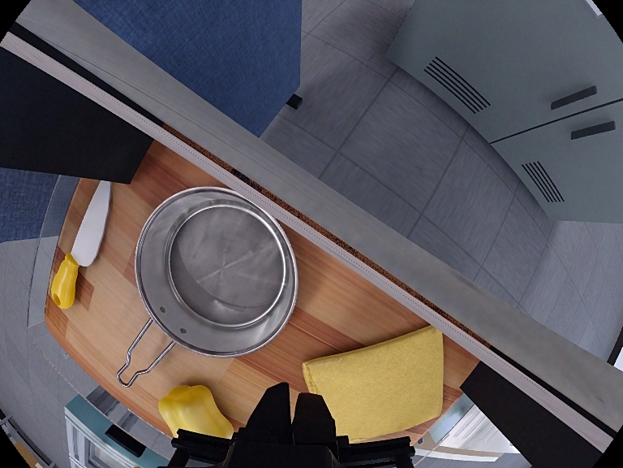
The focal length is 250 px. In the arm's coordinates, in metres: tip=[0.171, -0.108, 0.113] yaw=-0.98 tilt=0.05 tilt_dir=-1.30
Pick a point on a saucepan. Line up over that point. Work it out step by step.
Saucepan: pixel (208, 244)
Where the gripper would land: (295, 357)
Error right in the picture ~ -0.056 m
Error up in the picture ~ 0.081 m
Picture right, in the arm's axes = (cos(yaw), sin(yaw)) = (cos(-0.98), sin(-0.98)) = (0.557, -0.830)
Picture up, in the arm's axes = (-sin(yaw), cos(yaw)) = (0.830, 0.557)
Move = error right * picture right + error up * picture up = -0.056 * (0.557, -0.830) + 0.081 * (0.830, 0.557) = (0.036, 0.092) m
Target = tip + move = (0.171, -0.108) + (0.036, 0.092) = (0.207, -0.016) m
Distance to move = sqrt(0.036**2 + 0.092**2) = 0.099 m
Lined up before moving (within 0.02 m)? 0.099 >= 0.02, so no
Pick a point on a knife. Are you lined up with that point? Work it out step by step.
Knife: pixel (85, 246)
Where the gripper would land: (295, 357)
Error right in the picture ~ -0.167 m
Error up in the picture ~ 0.078 m
Picture right, in the arm's axes = (cos(yaw), sin(yaw)) = (cos(-0.98), sin(-0.98)) = (0.557, -0.830)
Picture up, in the arm's axes = (-sin(yaw), cos(yaw)) = (0.830, 0.557)
Move = error right * picture right + error up * picture up = -0.167 * (0.557, -0.830) + 0.078 * (0.830, 0.557) = (-0.028, 0.182) m
Target = tip + move = (0.171, -0.108) + (-0.028, 0.182) = (0.143, 0.074) m
Distance to move = sqrt((-0.028)**2 + 0.182**2) = 0.184 m
Lined up (within 0.02 m)? 0.184 >= 0.02, so no
